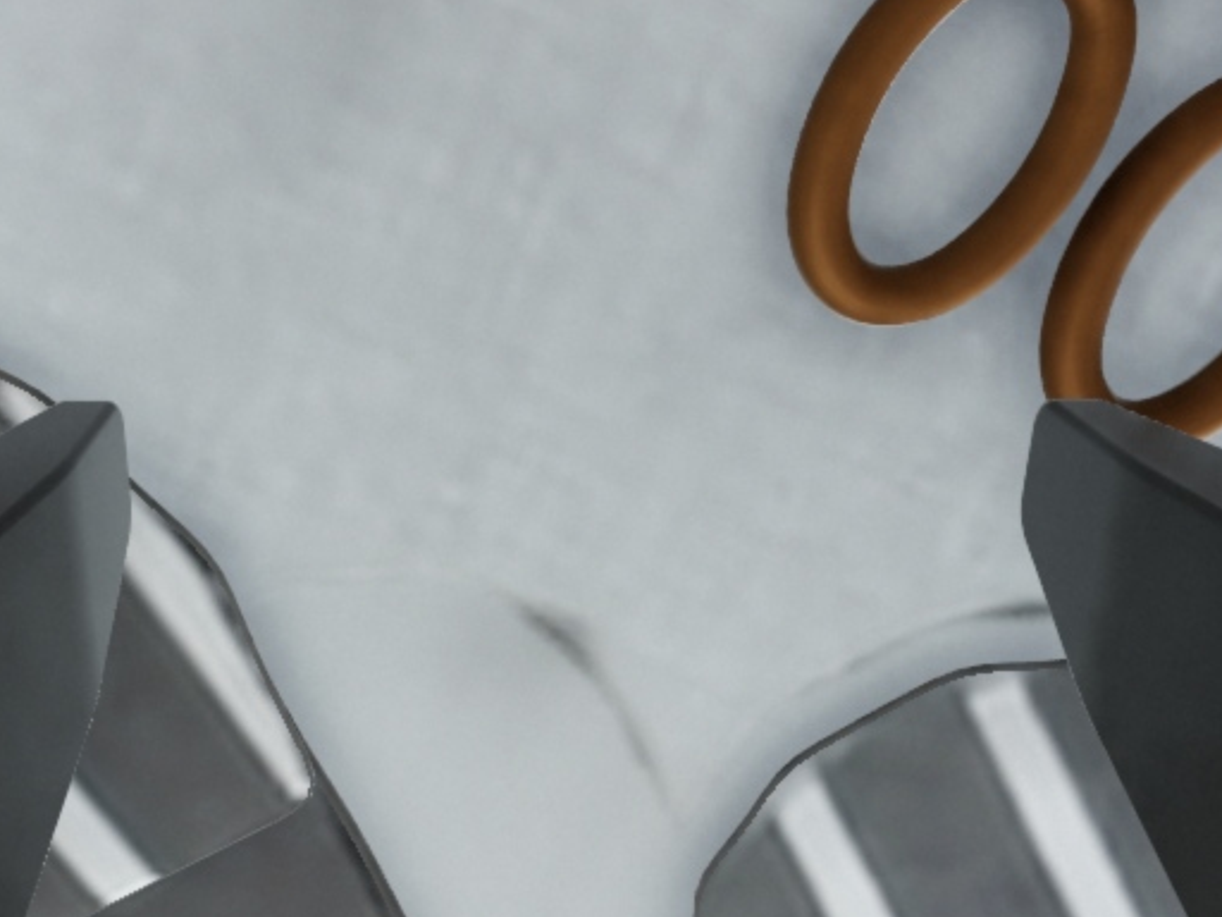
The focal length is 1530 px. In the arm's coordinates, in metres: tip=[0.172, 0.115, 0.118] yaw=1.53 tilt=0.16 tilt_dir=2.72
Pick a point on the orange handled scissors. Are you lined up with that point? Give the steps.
Orange handled scissors: at (855, 89)
Going straight down, the gripper lands at: (519, 322)
Error right in the picture ≈ 0.029 m
Error up in the picture ≈ 0.023 m
Picture right, in the arm's axes = (cos(yaw), sin(yaw)) = (cos(1.53), sin(1.53)) = (0.041, 0.999)
Picture up, in the arm's axes = (-sin(yaw), cos(yaw)) = (-0.999, 0.041)
Move = error right × picture right + error up × picture up = 0.029 × (0.041, 0.999) + 0.023 × (-0.999, 0.041) = (-0.022, 0.030) m
New position = tip + move = (0.172, 0.115) + (-0.022, 0.030) = (0.150, 0.145) m
Distance to move = √((-0.022)² + 0.030²) = 0.037 m
Lined up (within 0.02 m)? 0.037 ≥ 0.02, so no
